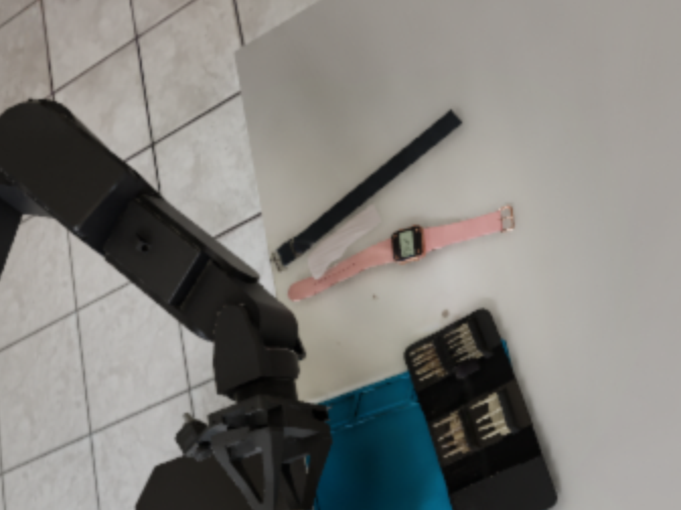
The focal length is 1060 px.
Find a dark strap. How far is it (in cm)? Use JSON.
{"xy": [414, 154], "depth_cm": 110.9}
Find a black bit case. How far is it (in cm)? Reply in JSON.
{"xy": [499, 426], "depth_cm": 98.9}
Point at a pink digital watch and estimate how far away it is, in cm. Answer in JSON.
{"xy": [414, 237], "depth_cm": 107.9}
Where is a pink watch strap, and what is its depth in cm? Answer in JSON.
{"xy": [329, 278], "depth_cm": 113.2}
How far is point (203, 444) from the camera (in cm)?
99.8
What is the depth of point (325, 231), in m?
1.150
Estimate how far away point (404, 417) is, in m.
1.051
